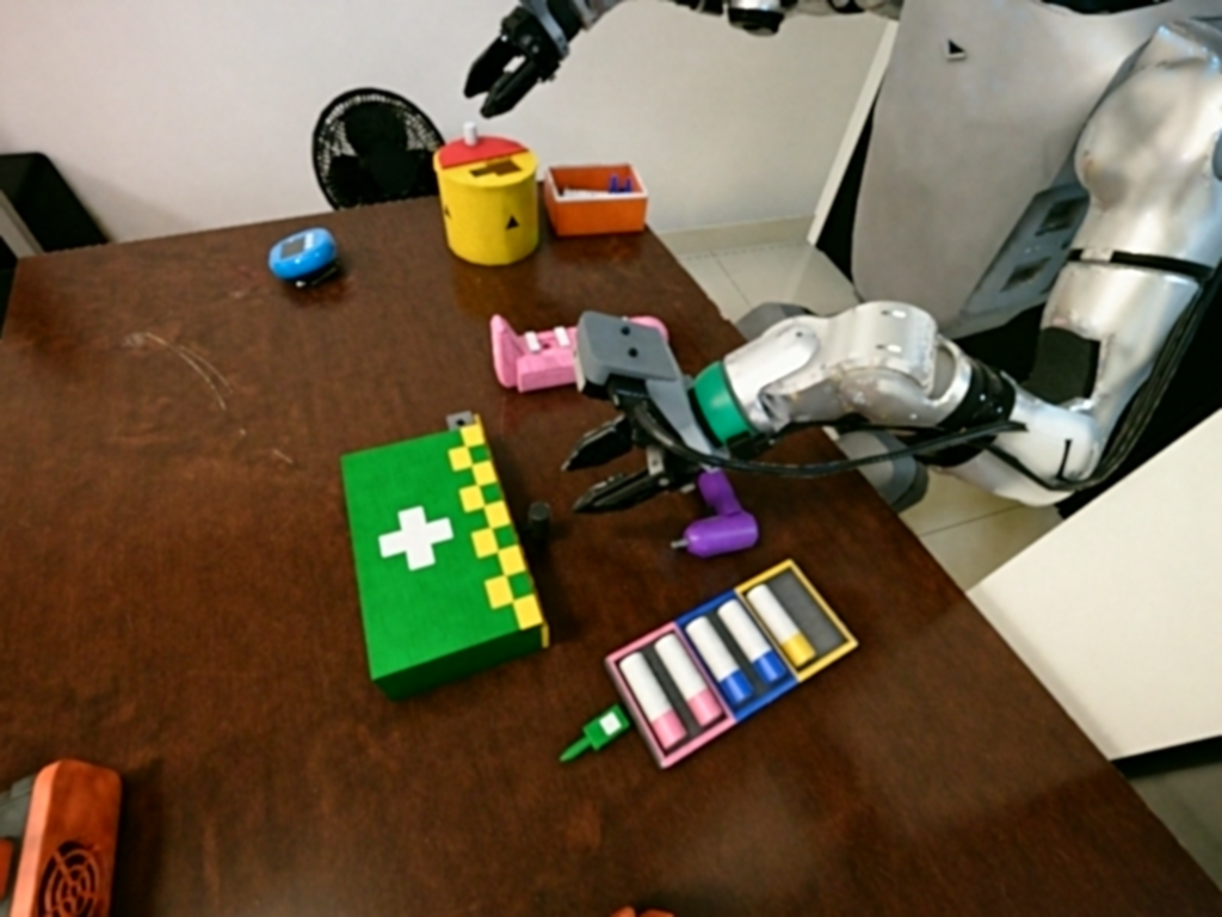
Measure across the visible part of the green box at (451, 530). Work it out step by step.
Physical size ≈ 18.8 cm
Opposite edges: (438, 433), (472, 674)
Size in pixels = √((472 - 438)² + (674 - 433)²) = 243 px
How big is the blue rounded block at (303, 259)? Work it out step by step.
Physical size ≈ 7.3 cm
Opposite edges: (275, 274), (335, 244)
Size in pixels = √((335 - 275)² + (274 - 244)²) = 67 px
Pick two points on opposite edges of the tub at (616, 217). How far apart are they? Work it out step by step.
Physical size ≈ 14.2 cm
Opposite edges: (545, 201), (647, 194)
Size in pixels = √((647 - 545)² + (201 - 194)²) = 102 px
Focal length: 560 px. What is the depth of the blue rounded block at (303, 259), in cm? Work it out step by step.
Depth = focal length · physical size / size in pixels = 560 · 7.3 / 67 = 61.0 cm
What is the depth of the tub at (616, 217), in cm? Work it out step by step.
Depth = focal length · physical size / size in pixels = 560 · 14.2 / 102 = 78.0 cm
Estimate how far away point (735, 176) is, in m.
1.876
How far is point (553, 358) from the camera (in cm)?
55.5
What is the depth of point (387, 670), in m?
0.350
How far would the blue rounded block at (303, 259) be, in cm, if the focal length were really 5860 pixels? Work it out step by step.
Depth = focal length · physical size / size in pixels = 5860 · 7.3 / 67 = 638.5 cm
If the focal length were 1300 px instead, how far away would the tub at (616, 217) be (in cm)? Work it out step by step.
Depth = focal length · physical size / size in pixels = 1300 · 14.2 / 102 = 181.0 cm
